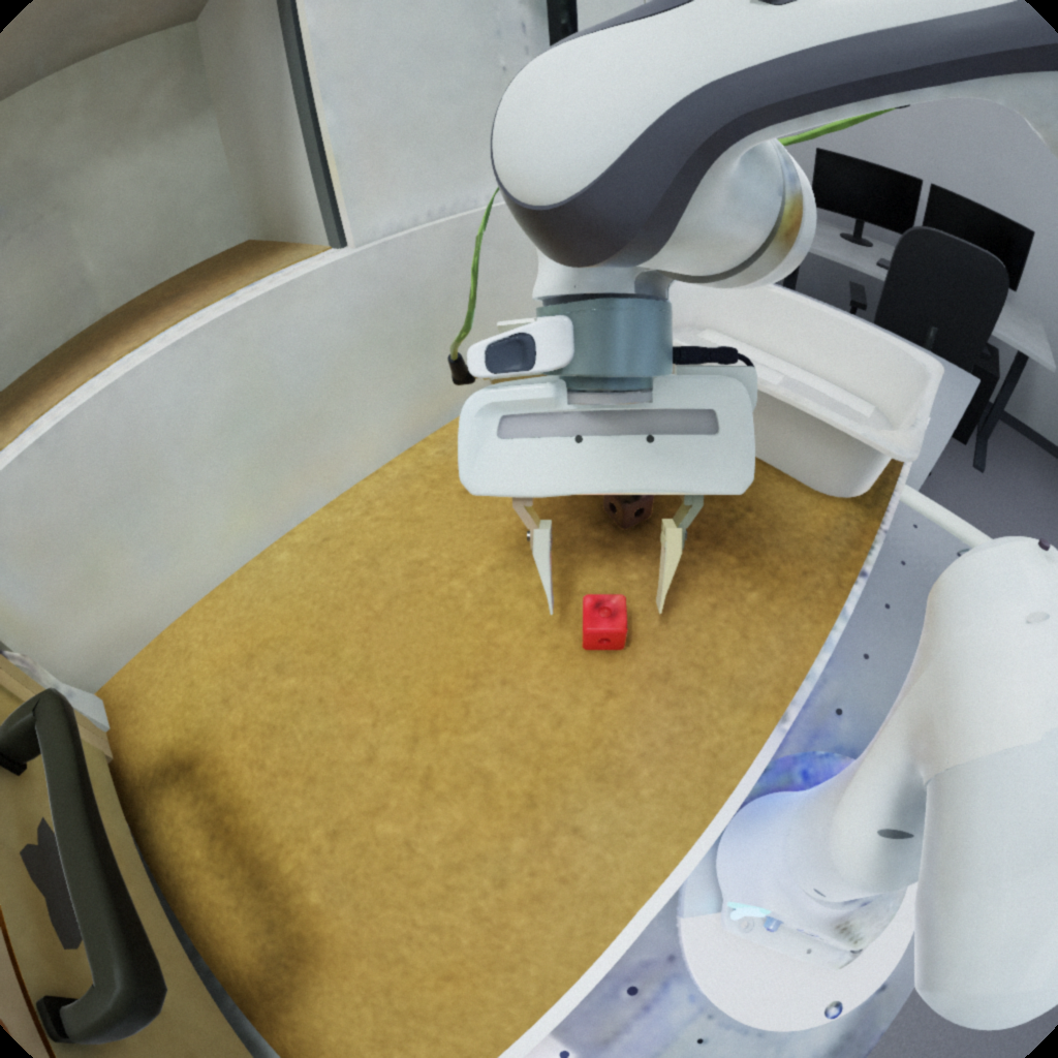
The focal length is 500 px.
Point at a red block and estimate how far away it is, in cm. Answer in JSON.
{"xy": [609, 625], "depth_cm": 35.9}
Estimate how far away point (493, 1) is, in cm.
30.1
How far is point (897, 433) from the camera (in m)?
0.373
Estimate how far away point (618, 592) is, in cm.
41.7
